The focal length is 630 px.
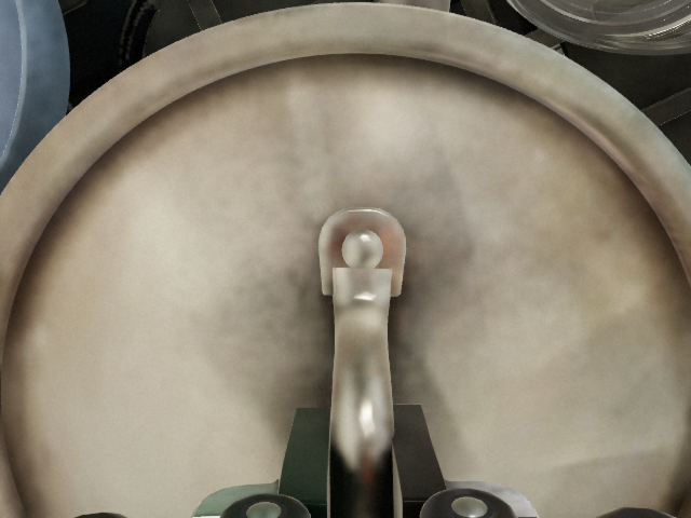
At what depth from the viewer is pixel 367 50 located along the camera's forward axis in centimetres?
14.2

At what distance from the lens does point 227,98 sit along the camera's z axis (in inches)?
5.69

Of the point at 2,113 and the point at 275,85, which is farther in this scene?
the point at 2,113

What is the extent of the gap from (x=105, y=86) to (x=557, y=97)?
0.326 feet

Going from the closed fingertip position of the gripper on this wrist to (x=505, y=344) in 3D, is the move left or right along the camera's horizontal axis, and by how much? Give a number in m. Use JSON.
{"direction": "right", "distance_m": 0.034}

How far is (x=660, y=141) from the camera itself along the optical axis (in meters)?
0.140

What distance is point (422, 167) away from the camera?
14.1cm

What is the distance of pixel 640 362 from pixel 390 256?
68 mm

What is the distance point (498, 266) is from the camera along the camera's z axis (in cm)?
14.1

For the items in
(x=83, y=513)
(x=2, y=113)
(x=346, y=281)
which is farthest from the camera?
(x=2, y=113)

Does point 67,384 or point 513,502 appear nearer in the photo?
point 513,502

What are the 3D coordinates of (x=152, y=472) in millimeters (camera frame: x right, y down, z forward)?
(-45, 50, 148)

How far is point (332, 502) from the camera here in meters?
0.103

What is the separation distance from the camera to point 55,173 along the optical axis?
14.0 cm

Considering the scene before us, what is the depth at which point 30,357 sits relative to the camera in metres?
0.153

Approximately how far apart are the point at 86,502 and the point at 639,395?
0.450 ft

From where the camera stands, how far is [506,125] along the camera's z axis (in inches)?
5.72

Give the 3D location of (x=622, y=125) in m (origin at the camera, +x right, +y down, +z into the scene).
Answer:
(0.062, -0.030, 0.140)

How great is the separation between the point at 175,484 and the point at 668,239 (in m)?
0.132

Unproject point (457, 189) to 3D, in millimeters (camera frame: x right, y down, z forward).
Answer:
(25, -16, 141)

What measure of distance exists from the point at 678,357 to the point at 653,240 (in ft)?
0.099

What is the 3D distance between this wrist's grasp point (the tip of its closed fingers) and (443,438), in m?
0.027

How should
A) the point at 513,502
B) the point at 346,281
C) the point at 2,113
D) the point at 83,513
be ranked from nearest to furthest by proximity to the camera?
the point at 513,502 < the point at 346,281 < the point at 83,513 < the point at 2,113

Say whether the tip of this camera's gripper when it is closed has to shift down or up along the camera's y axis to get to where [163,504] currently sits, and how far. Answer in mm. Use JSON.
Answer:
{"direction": "down", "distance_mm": 20}

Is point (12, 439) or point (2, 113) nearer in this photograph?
point (12, 439)

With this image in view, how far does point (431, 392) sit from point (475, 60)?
7.4 cm

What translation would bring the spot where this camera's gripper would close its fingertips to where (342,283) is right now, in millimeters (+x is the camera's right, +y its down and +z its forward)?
(-3, -33, 11)
